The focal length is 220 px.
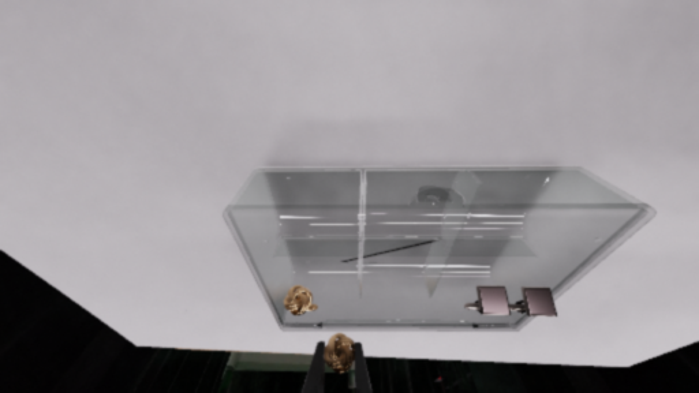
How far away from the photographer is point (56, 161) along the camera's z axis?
0.436ft

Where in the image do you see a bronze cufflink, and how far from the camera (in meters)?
(333, 354), 0.096 meters

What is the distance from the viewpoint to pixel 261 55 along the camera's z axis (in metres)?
0.098

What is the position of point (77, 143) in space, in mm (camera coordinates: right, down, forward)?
(-157, -30, 125)

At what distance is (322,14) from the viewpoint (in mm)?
89

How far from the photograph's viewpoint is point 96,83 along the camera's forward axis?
0.106m

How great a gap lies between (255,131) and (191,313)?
0.261m

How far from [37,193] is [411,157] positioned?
25.0 centimetres

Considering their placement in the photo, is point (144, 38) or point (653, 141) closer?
point (144, 38)

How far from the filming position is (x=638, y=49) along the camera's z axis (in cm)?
9.6

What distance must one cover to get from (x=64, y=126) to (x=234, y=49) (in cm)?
11.0

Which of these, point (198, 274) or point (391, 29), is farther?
point (198, 274)

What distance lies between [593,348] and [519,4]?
1.579ft

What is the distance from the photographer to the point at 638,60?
0.098m

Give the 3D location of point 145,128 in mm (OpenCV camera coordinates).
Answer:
(-112, -37, 120)

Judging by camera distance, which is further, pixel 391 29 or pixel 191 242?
pixel 191 242

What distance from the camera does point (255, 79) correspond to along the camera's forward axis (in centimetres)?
10.4

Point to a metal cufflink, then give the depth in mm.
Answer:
(535, 300), 116 mm

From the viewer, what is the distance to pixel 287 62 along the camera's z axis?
0.327ft
